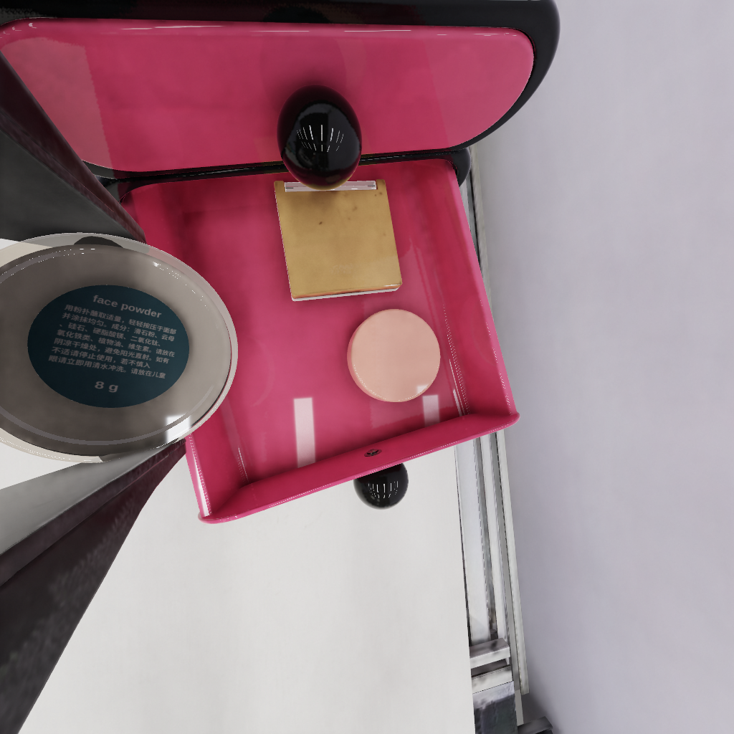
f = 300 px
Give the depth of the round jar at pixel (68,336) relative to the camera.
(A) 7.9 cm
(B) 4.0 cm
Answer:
(A) 7.9 cm
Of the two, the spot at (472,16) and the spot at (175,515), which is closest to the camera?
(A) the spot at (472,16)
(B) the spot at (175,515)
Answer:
(A) the spot at (472,16)
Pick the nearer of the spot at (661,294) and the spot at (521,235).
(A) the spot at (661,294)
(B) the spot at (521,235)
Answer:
(A) the spot at (661,294)
